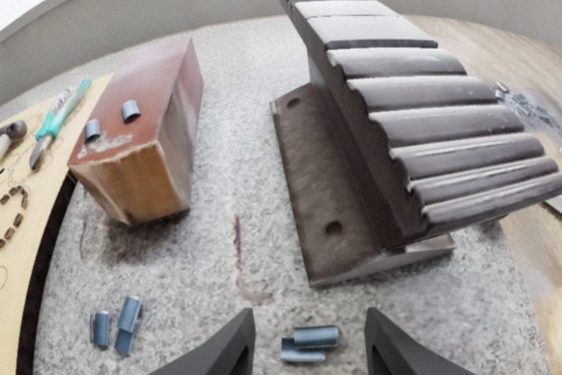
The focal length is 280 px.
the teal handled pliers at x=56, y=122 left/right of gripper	Left.
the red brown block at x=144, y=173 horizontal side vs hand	Left.
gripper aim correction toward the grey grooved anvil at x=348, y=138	Right: 24 millimeters and up: 55 millimeters.
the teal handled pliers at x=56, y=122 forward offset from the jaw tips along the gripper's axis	174 millimeters.
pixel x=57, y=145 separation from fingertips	329 millimeters.
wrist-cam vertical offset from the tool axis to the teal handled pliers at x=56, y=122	Up: 84 millimeters.
